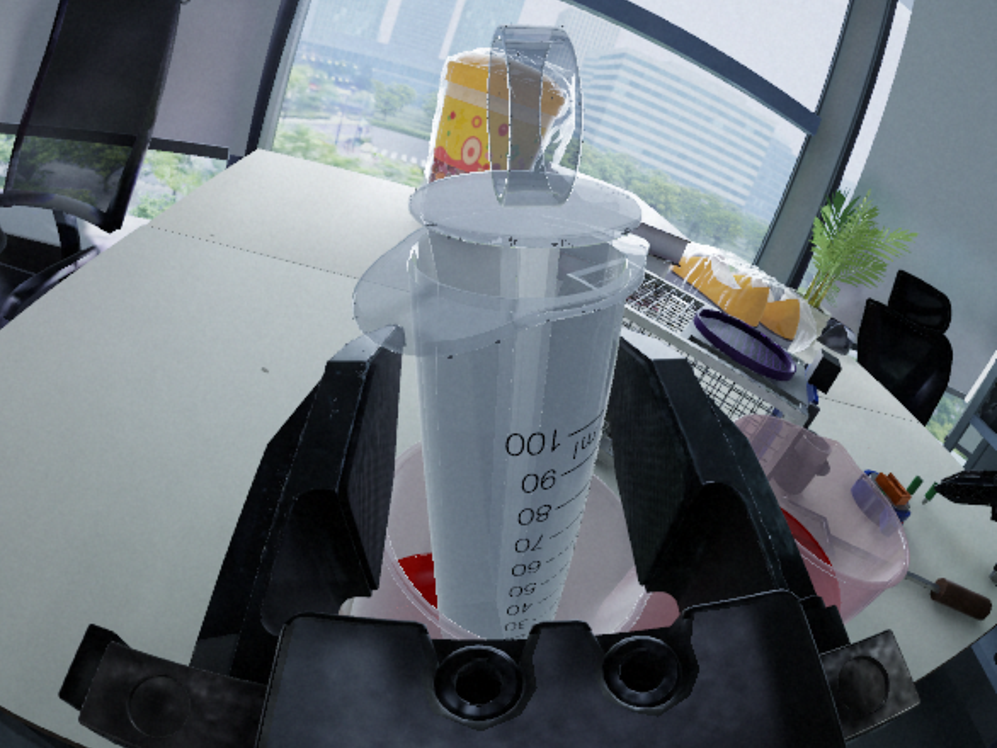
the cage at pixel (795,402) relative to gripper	0.19m right, 0.12m down and 0.10m forward
